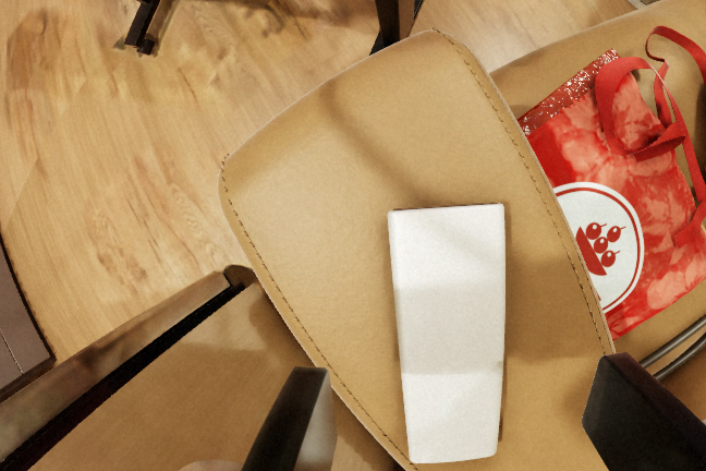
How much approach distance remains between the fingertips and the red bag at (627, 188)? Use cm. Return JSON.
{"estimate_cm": 23.2}
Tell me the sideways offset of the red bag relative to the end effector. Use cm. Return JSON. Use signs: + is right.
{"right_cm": 20.8}
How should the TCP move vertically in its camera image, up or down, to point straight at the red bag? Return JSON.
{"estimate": "up"}
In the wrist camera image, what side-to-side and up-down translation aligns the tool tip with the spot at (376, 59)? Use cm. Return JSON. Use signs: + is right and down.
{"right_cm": -2.3, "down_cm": -8.4}
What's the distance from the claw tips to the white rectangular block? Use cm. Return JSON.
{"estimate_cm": 2.6}
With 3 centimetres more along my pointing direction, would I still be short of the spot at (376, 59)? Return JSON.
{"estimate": true}
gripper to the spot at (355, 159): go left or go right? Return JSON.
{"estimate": "left"}
